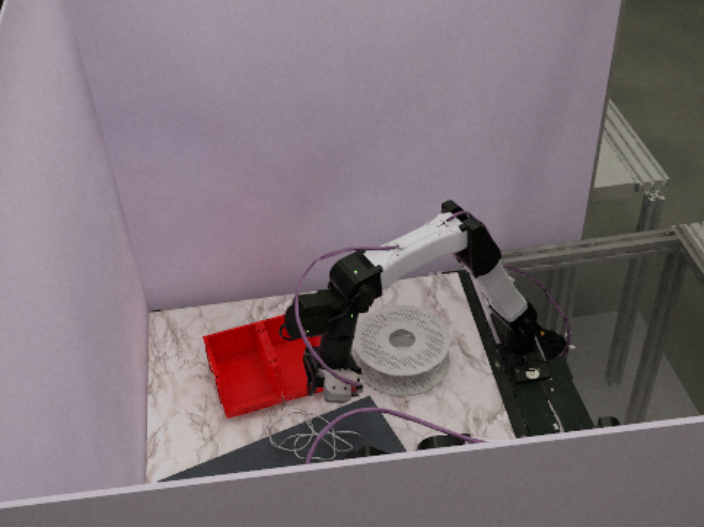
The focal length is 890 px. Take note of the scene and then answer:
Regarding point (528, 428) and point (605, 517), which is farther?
point (528, 428)

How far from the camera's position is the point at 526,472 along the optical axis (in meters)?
0.61

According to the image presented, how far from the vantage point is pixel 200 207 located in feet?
6.24

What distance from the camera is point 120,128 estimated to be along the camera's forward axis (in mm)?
1744

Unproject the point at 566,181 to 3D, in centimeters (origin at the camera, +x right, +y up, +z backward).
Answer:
(49.0, 18.8, -205.1)

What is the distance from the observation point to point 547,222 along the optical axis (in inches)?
83.54

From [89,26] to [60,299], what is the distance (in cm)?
61.7

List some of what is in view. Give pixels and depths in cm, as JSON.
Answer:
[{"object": "empty plastic spool", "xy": [398, 350], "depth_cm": 182.3}]

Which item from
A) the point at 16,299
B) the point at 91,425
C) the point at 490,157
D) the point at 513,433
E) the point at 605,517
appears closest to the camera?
the point at 605,517

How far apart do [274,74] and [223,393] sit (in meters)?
0.64

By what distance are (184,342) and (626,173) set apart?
1.23 meters

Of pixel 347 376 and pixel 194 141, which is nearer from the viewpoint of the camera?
pixel 347 376

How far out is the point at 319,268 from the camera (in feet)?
6.82

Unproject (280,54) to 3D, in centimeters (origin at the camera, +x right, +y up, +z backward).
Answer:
(-13.7, 40.0, -170.9)

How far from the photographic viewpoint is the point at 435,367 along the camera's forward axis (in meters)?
1.87

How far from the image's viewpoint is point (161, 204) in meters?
1.88

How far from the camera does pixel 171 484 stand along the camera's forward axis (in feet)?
1.90

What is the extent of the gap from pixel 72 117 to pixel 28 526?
39.72 inches
